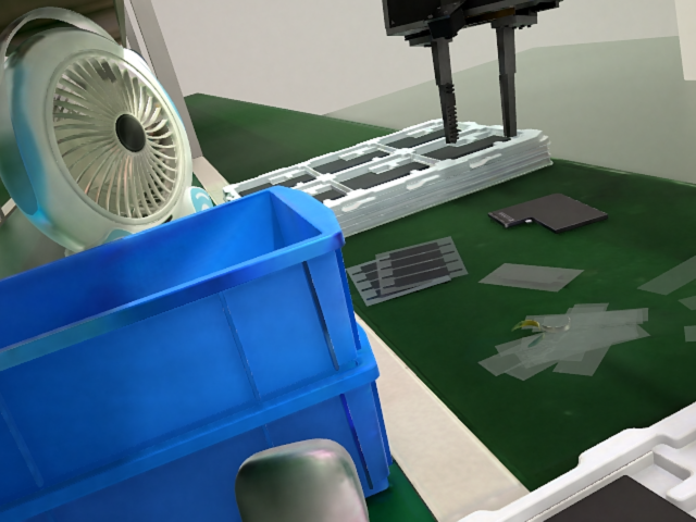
Which is further off, the point at (532, 342) or the point at (642, 206)?
point at (642, 206)
What's the camera depth reading for the point at (112, 410)? (Unit: cm) Just the number.
27.9
Check if the point at (679, 418) is closer to camera than the point at (24, 191). Answer yes or no.
yes
So how far away from us is the point at (34, 126) in this picture? (Unit: cm) Just the number.
67.3
How far away from the viewer does the point at (88, 87) sit? (Unit: cm) Just the number.
73.2
In three-dimensional space, how far apart are the point at (112, 410) and the point at (532, 342)? (Unit: cm) Just the number.
22.7
What's the spatial distance between the point at (88, 87) and the point at (34, 126)? (Unit: cm) Just the number.
8.3
